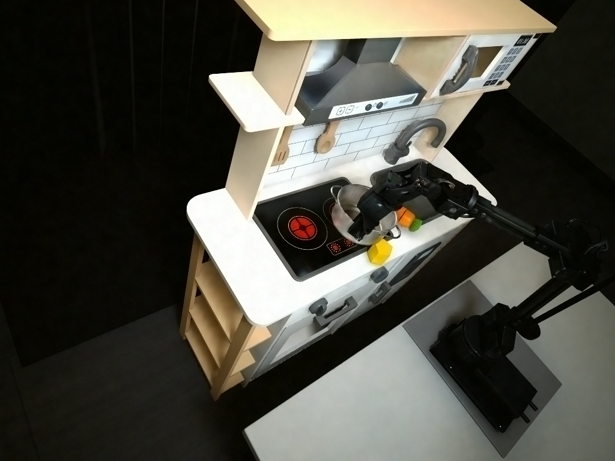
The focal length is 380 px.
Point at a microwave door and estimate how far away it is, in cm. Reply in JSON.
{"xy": [471, 61], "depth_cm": 66.8}
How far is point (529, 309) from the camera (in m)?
0.695
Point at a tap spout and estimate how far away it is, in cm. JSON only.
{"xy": [442, 133], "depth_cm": 98.5}
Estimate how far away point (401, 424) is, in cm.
73.9
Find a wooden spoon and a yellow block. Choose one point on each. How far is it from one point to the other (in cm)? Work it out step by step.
Wooden spoon: at (327, 141), depth ≈ 79.4 cm
Yellow block: at (378, 251), depth ≈ 76.5 cm
Offset in the image plane ≈ 24.5 cm
Depth offset = 79.4 − 76.5 = 2.9 cm
Total distance = √(offset in the image plane² + depth offset²) = √(24.5² + 2.9²) = 24.7 cm
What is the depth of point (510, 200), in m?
2.130
